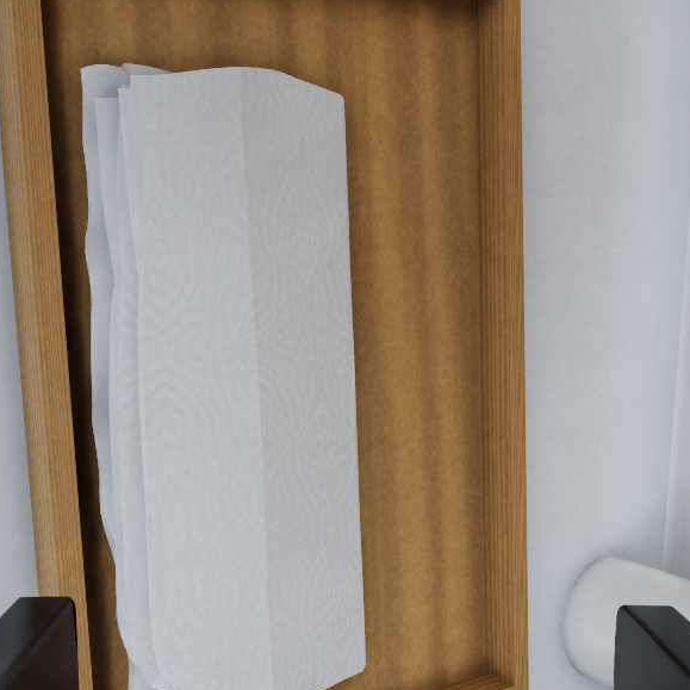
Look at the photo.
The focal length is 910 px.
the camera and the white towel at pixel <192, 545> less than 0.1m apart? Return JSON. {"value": false}
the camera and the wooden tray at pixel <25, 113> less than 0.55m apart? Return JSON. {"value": true}
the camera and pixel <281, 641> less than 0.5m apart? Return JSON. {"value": true}
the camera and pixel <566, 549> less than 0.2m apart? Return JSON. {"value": false}
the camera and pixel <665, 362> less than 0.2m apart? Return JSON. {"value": false}
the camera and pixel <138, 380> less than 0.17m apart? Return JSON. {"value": false}
